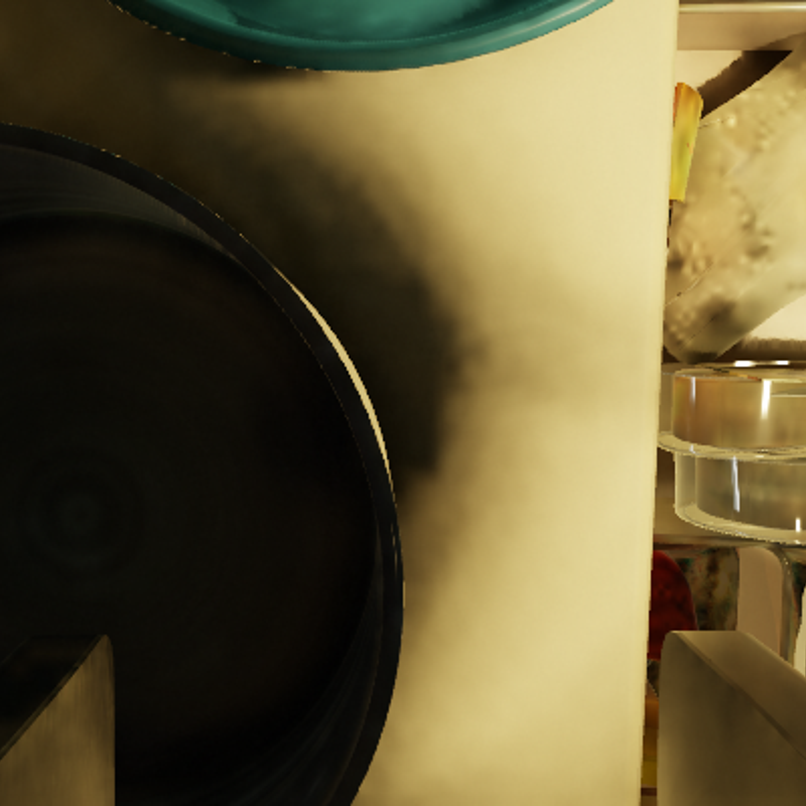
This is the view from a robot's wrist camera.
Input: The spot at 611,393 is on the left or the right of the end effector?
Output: Right.
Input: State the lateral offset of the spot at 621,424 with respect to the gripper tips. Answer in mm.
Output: 37 millimeters to the right.
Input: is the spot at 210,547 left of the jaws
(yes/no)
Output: Yes.
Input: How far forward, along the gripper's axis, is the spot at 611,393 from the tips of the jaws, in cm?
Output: 8.4 centimeters.
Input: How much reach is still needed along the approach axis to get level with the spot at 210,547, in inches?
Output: 3.4 inches.
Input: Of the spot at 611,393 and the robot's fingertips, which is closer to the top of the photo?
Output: The spot at 611,393.
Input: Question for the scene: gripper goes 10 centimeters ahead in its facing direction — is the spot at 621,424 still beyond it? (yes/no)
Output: No.
